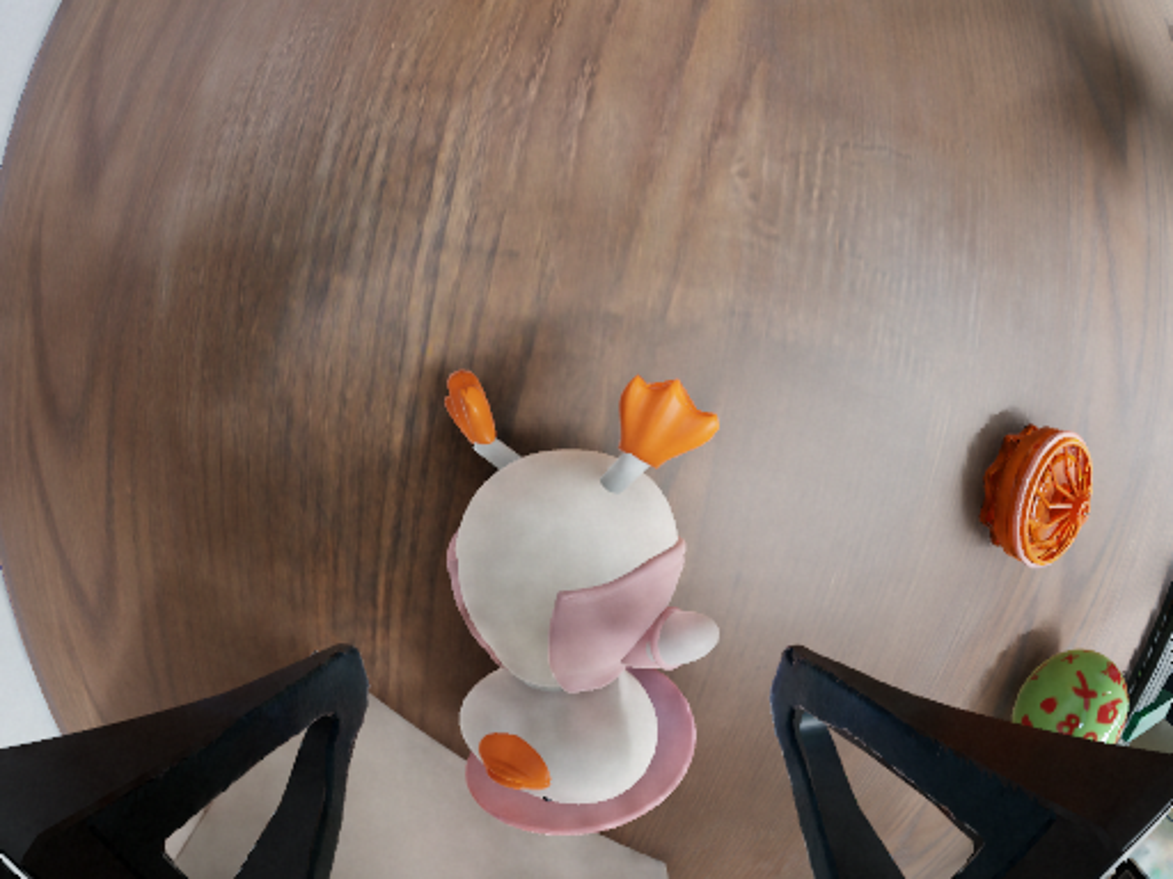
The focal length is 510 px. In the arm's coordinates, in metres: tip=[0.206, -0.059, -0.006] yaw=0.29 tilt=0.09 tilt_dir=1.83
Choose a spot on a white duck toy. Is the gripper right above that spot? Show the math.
White duck toy: pixel (594, 527)
Spot straight below the gripper: (569, 665)
Offset right in the image ≈ 0.005 m
Offset up in the image ≈ 0.030 m
Image right, in the arm's axes = (cos(yaw), sin(yaw)) = (cos(0.29), sin(0.29)) = (0.958, 0.286)
Image up, in the arm's axes = (-sin(yaw), cos(yaw)) = (-0.286, 0.958)
Move = offset right × image right + offset up × image up = 0.005 × (0.958, 0.286) + 0.030 × (-0.286, 0.958) = (-0.004, 0.030) m
Goal = tip + move = (0.206, -0.059) + (-0.004, 0.030) = (0.202, -0.029) m
Distance to move = √((-0.004)² + 0.030²) = 0.030 m
Lined up (within 0.02 m)? 0.030 ≥ 0.02, so no
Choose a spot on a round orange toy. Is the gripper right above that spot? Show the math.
Round orange toy: pixel (1048, 472)
Spot straight below the gripper: (569, 665)
Offset right in the image ≈ 0.162 m
Offset up in the image ≈ 0.033 m
Image right, in the arm's axes = (cos(yaw), sin(yaw)) = (cos(0.29), sin(0.29)) = (0.958, 0.286)
Image up, in the arm's axes = (-sin(yaw), cos(yaw)) = (-0.286, 0.958)
Move = offset right × image right + offset up × image up = 0.162 × (0.958, 0.286) + 0.033 × (-0.286, 0.958) = (0.146, 0.078) m
Goal = tip + move = (0.206, -0.059) + (0.146, 0.078) = (0.352, 0.019) m
Distance to move = √(0.146² + 0.078²) = 0.166 m
Lined up (within 0.02 m)? 0.166 ≥ 0.02, so no
